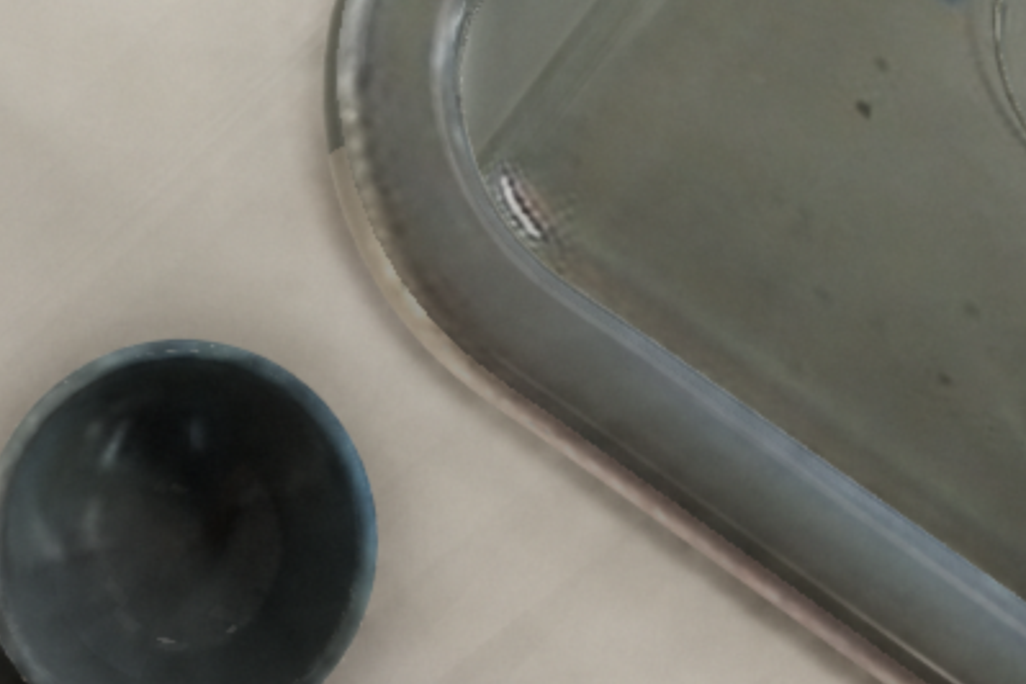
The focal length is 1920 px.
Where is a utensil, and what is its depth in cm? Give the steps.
Position in the image: (101, 515)
Edge pixels: (5, 651), (346, 651)
Span in the image = 346 - 5 = 341 px
Physical span ≈ 3.1 cm
Distance from the camera = focal length · physical span / span in the image = 1920 · 3.1 / 341 = 17.5 cm
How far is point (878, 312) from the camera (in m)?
0.27
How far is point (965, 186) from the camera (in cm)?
27.8
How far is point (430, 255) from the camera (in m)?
0.20
